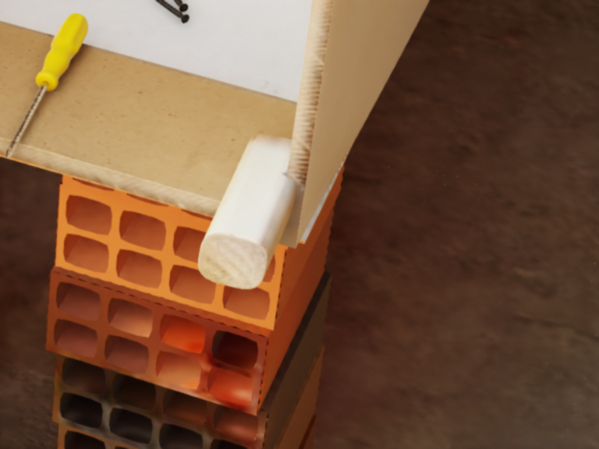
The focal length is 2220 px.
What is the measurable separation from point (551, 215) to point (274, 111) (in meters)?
1.202

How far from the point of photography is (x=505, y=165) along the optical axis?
2980 mm

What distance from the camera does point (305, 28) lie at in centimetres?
189.7

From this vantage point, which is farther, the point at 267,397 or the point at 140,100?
the point at 267,397

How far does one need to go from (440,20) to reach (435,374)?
0.731 meters

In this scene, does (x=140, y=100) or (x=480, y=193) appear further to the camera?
(x=480, y=193)

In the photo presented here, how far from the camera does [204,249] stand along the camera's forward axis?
160.0 centimetres

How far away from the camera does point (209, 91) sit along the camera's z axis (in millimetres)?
1775

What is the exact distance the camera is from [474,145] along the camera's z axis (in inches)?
118.33

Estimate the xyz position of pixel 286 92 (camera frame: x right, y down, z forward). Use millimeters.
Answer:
(-11, -109, 1825)

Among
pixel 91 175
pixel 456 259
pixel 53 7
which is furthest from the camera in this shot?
pixel 456 259

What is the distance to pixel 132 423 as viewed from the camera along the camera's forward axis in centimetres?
202.4

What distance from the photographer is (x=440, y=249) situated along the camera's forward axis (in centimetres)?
283.4

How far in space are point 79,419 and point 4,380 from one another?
0.565 m

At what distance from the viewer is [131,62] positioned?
5.883 feet

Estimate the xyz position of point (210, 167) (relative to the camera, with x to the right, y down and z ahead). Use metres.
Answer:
(-0.068, -0.044, 1.701)

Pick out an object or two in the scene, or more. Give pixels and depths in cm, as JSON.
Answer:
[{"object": "yellow screwdriver", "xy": [65, 37], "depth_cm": 177.3}]

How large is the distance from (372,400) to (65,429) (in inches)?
25.69
